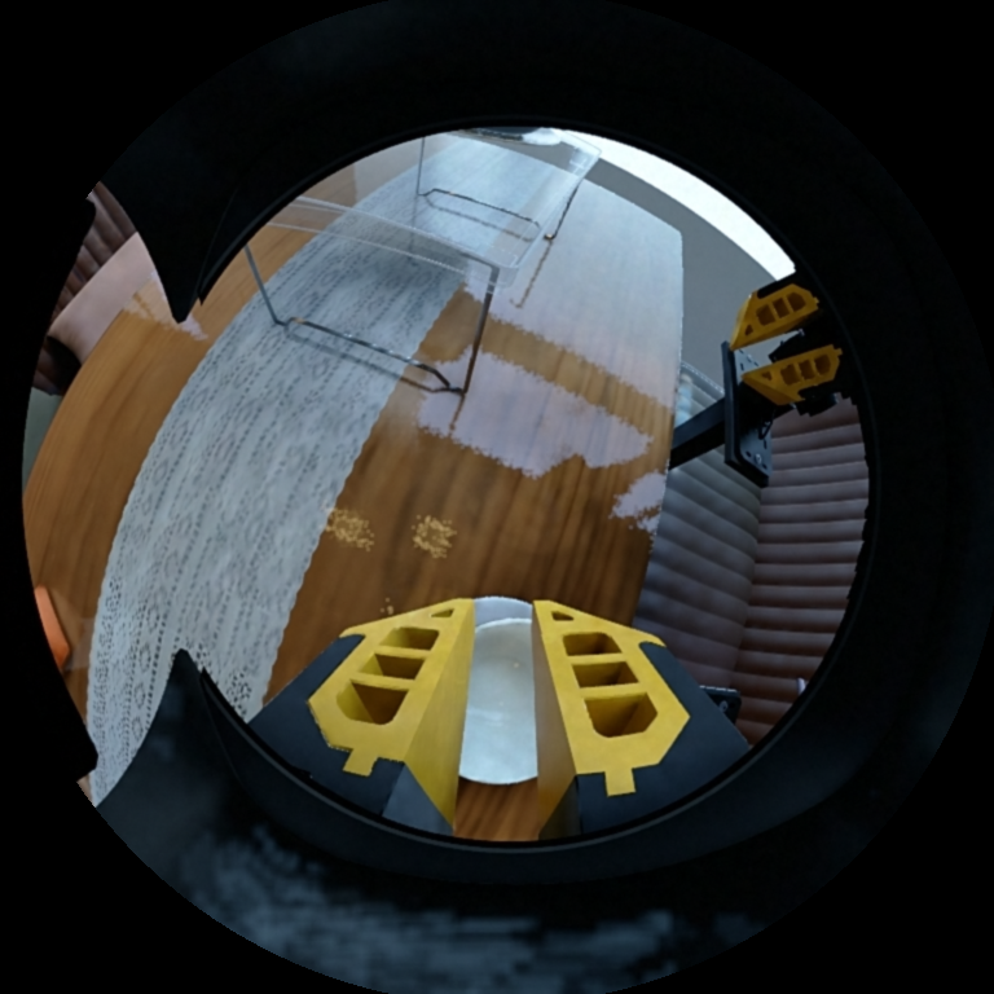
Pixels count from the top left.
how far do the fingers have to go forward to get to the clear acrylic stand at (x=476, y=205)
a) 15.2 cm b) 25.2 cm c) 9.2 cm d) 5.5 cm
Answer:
a) 15.2 cm
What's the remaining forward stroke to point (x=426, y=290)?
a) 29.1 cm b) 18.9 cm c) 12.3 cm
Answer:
a) 29.1 cm
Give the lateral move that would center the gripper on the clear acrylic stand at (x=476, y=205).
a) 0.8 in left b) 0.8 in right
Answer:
a) 0.8 in left
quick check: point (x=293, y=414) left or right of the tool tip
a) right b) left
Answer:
b) left
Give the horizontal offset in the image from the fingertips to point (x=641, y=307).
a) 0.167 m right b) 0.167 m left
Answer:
a) 0.167 m right
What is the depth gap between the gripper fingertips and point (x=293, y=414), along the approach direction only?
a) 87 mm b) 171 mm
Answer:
b) 171 mm
